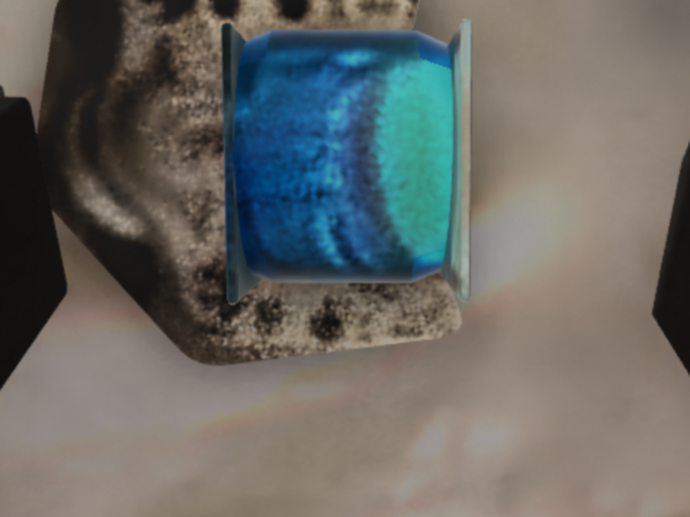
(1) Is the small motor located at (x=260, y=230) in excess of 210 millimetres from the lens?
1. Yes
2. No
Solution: 2.
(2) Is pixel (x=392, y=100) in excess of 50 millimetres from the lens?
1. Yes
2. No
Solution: 1.
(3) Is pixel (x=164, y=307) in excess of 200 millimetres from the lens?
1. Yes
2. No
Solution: 2.
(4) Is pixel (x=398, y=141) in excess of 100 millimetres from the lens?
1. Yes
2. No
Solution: 2.
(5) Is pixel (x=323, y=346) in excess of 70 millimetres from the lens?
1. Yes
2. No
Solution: 1.
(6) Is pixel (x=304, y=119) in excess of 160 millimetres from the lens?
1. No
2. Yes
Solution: 1.
